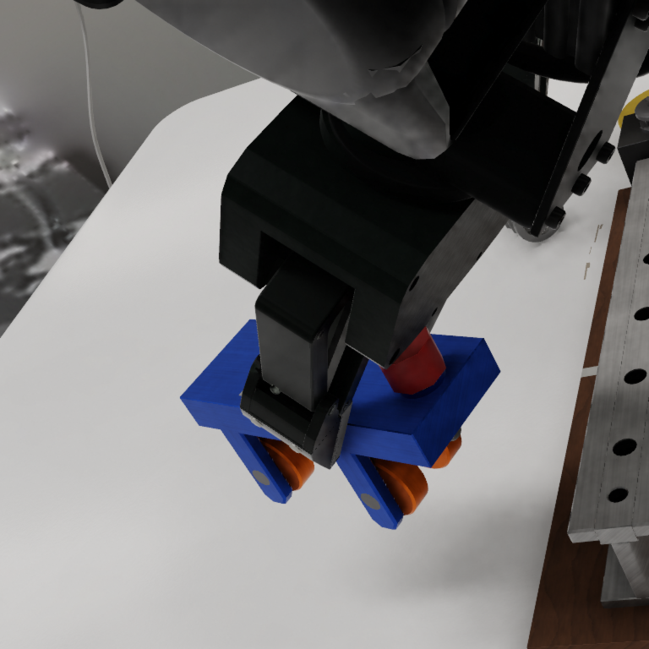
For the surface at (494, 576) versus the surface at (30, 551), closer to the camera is the surface at (494, 576).
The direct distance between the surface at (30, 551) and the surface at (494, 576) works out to 279 mm.
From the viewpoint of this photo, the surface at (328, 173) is 308 mm away.
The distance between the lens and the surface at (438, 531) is 529 mm.
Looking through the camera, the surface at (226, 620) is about 545 mm away.
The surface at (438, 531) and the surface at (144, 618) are 145 mm apart.
